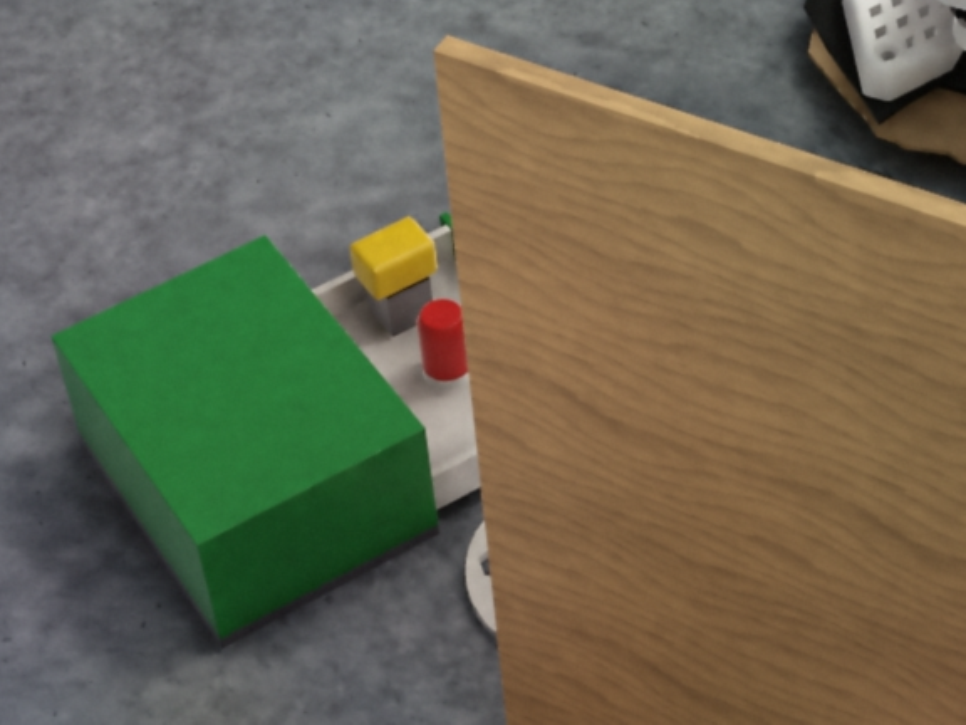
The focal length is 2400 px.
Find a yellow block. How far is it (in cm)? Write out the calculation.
Position in the image: (410, 259)
Edges: (355, 276), (430, 239)
Size in the image = sqrt((430 - 355)^2 + (276 - 239)^2) = 84 px
True size ≈ 2.6 cm
Depth = focal length * true size / size in the image = 2400 * 2.6 / 84 = 74.3 cm
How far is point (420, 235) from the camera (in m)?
0.707
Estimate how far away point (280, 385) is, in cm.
66.1
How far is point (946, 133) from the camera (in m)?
0.760
